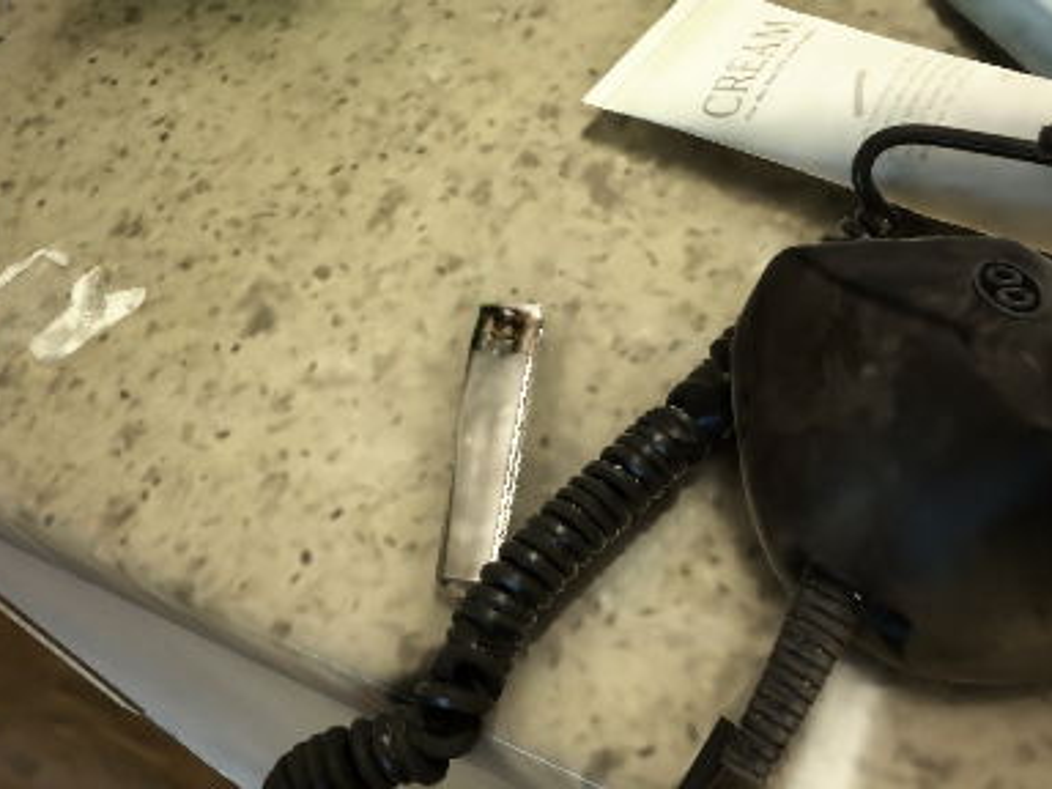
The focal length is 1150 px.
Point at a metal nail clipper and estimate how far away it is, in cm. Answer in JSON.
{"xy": [472, 480], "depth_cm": 19.5}
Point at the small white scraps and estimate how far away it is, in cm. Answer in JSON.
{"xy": [56, 316], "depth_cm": 23.4}
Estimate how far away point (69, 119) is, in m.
0.27
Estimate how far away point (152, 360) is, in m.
0.23
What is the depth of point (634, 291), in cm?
22.3
